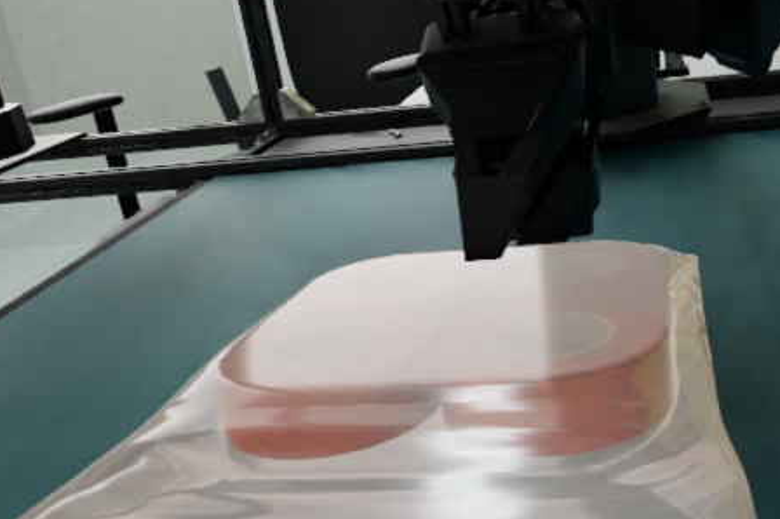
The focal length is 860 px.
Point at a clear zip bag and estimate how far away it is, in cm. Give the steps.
Position in the image: (551, 387)
Opposite edges: (41, 500), (741, 466)
Span in the image = √((741 − 41)² + (500 − 466)²) = 701 px
Real span ≈ 14.0 cm
Distance = focal length × real span / span in the image = 860 × 14.0 / 701 = 17.2 cm
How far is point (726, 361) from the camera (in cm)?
35.3
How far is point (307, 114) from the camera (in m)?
0.879
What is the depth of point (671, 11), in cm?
38.2
